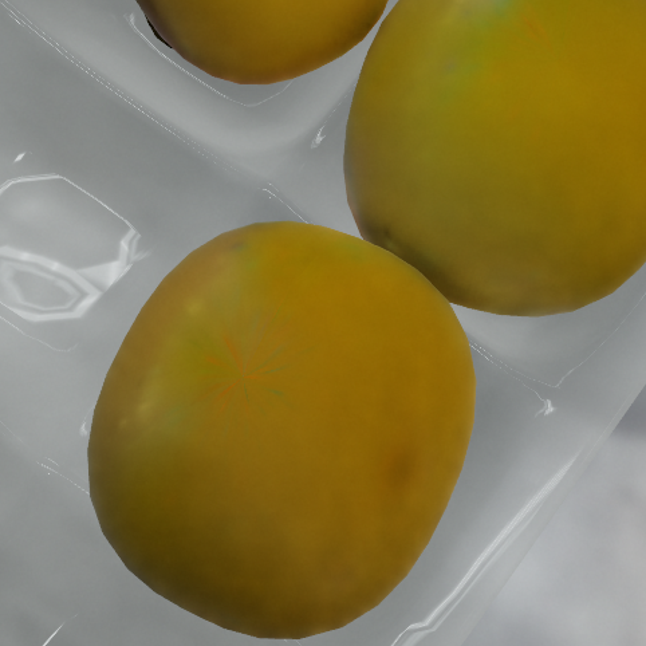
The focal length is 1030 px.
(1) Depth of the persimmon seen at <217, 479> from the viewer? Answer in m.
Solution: Around 0.114 m.
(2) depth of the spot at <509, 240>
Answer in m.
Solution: Around 0.129 m.
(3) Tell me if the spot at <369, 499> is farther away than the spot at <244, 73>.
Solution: Nope.
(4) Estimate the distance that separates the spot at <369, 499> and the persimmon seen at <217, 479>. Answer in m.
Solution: Around 0.017 m.
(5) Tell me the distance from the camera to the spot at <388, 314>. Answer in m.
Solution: Around 0.121 m.
